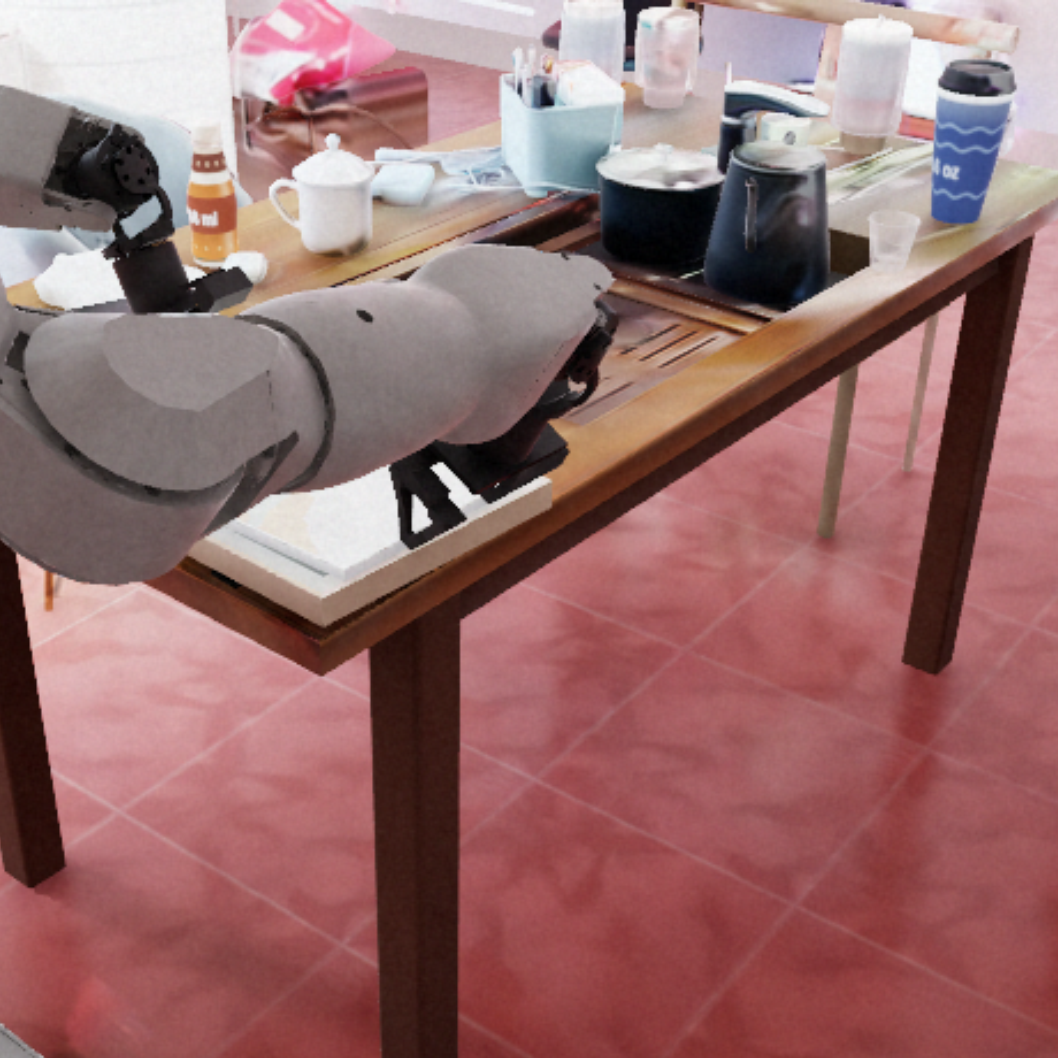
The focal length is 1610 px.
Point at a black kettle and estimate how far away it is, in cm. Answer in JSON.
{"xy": [771, 215], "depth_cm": 187.0}
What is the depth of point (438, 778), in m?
1.428
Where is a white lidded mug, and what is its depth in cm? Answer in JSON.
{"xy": [320, 226], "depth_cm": 188.8}
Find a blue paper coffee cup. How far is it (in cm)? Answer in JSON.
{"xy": [967, 141], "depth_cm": 195.1}
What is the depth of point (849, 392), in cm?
266.4
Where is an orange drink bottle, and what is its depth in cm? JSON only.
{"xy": [212, 238], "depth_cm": 185.9}
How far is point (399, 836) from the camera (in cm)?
145.7
